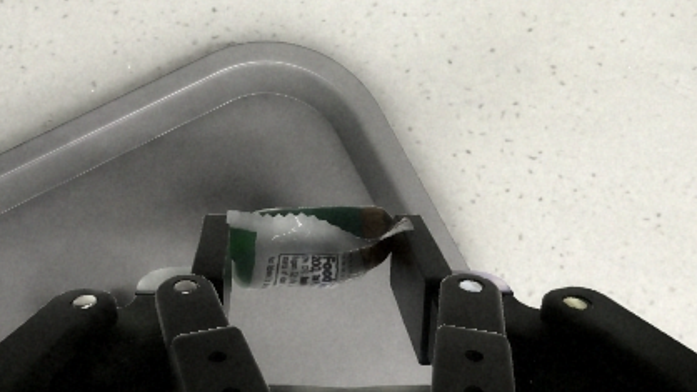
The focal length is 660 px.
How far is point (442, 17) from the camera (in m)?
0.321
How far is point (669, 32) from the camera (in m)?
0.318
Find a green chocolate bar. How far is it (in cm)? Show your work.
Pixel: (337, 259)
Edges: (320, 206), (324, 288)
Span in pixels = √((324 − 320)² + (288 − 206)²) = 82 px
Real span ≈ 2.2 cm
Distance = focal length × real span / span in pixels = 660 × 2.2 / 82 = 17.7 cm
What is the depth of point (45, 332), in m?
0.117
